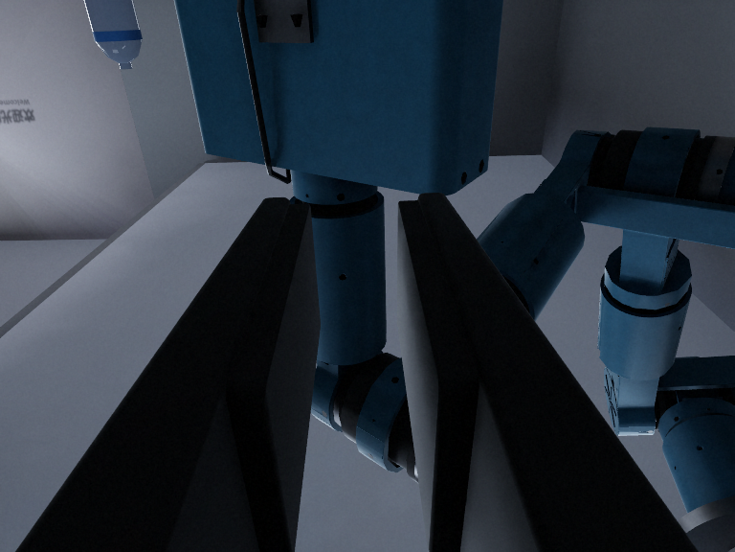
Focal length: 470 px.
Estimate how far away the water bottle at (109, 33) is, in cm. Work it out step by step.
Real size ~ 14.9 cm
Endpoints: (93, 37), (139, 26)
Size in the image = sqrt((139 - 93)**2 + (37 - 26)**2) = 47 px
Depth = focal length * real size / size in the image = 470 * 14.9 / 47 = 149.0 cm
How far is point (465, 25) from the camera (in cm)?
15.2
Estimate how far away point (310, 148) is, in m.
0.202
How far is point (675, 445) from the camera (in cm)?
54.9
